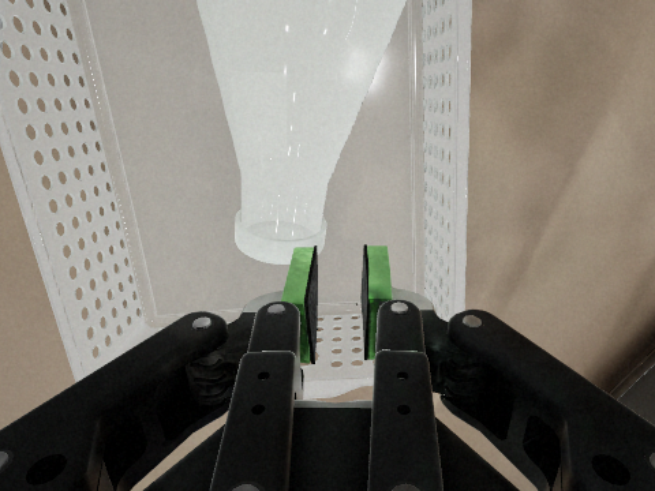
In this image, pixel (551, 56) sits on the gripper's right.
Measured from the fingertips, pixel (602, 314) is 24.3 centimetres away.
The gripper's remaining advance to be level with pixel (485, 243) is 12.6 centimetres.
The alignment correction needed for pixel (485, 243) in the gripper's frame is 9.4 centimetres right and 4.8 centimetres down.
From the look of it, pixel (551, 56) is 26.1 centimetres from the camera.
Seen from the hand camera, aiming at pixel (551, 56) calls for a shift up.
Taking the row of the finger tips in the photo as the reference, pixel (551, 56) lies above it.
